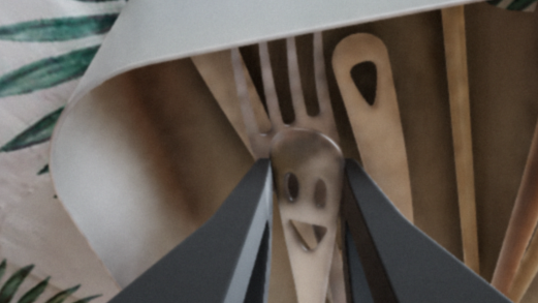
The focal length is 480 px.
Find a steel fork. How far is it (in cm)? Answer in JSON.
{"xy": [254, 135], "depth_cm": 14.1}
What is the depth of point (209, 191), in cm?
16.7
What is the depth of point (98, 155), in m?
0.11
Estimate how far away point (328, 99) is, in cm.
14.4
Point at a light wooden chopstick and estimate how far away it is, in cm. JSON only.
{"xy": [455, 13], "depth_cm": 12.6}
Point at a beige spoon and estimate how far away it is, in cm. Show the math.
Location: (371, 120)
Edge pixels: (354, 135), (401, 125)
Apparent size = √((401 − 354)² + (135 − 125)²) = 48 px
Actual size ≈ 1.4 cm
Depth = focal length × actual size / apparent size = 480 × 1.4 / 48 = 14.0 cm
